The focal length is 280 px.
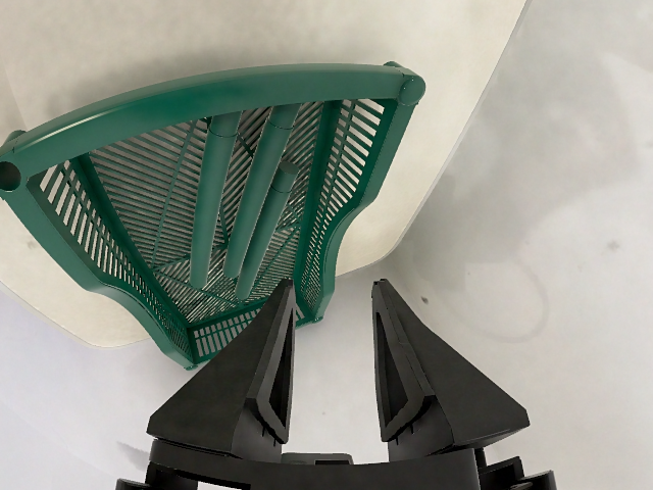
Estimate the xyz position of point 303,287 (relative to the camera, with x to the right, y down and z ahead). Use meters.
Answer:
(-0.036, 0.066, 0.439)

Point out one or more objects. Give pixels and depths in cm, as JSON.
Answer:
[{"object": "green pole", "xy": [281, 127], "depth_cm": 17.9}, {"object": "green basket", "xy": [88, 121], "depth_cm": 7.7}]

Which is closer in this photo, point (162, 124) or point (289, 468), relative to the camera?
point (289, 468)

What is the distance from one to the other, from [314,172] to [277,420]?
226mm

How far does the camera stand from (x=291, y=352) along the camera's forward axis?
0.10m

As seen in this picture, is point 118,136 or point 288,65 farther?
point 288,65

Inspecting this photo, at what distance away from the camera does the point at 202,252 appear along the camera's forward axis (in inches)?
9.54

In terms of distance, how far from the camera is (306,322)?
0.45 meters

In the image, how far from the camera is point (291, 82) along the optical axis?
115mm

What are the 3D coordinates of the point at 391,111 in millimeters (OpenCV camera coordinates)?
(41, -85, 164)

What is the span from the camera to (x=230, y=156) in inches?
7.07

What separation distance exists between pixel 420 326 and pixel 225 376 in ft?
0.19

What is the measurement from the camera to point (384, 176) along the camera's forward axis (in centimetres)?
21.4

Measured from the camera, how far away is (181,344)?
0.34 meters

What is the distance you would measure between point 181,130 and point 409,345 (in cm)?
18.4

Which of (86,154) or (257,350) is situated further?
(86,154)

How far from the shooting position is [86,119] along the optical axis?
76 millimetres

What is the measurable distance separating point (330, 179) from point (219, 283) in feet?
0.65
